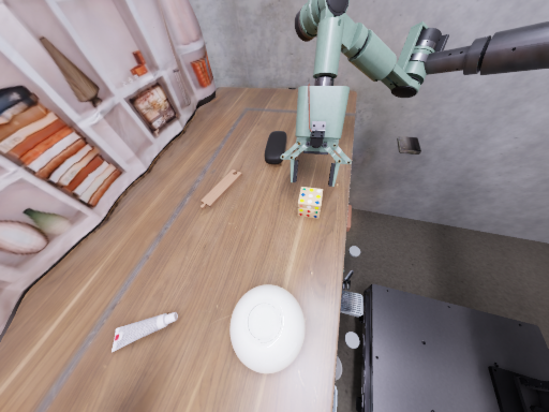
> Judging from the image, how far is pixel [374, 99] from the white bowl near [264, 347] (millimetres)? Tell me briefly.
Around 1070 millimeters.
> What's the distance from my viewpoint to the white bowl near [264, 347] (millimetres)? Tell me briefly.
The white bowl near [264, 347] sits about 296 millimeters away.
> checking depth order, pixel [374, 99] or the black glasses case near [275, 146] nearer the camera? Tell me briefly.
The black glasses case near [275, 146] sits closer.
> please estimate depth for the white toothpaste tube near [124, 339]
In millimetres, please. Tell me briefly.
Depth: 359 millimeters.
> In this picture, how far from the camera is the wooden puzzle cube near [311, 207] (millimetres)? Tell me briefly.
The depth is 464 millimeters.
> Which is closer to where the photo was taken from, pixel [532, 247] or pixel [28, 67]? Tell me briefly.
Pixel [28, 67] is nearer.
